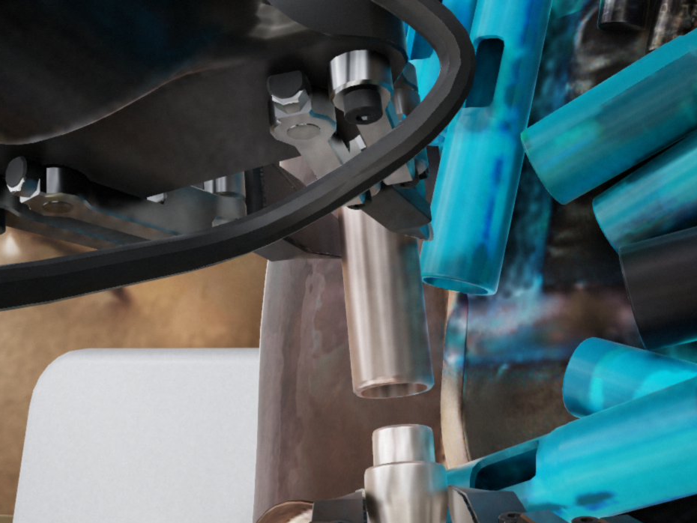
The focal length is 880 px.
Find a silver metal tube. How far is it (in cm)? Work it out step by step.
Position in the image: (405, 346)
Endpoints: (345, 304), (424, 297)
Apparent size = √((424 − 345)² + (304 − 297)²) = 79 px
Physical size ≈ 2.1 cm
Distance = focal length × physical size ÷ apparent size = 880 × 2.1 ÷ 79 = 23.4 cm
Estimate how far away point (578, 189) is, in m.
0.299
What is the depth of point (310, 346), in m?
0.362
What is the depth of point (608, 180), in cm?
30.1
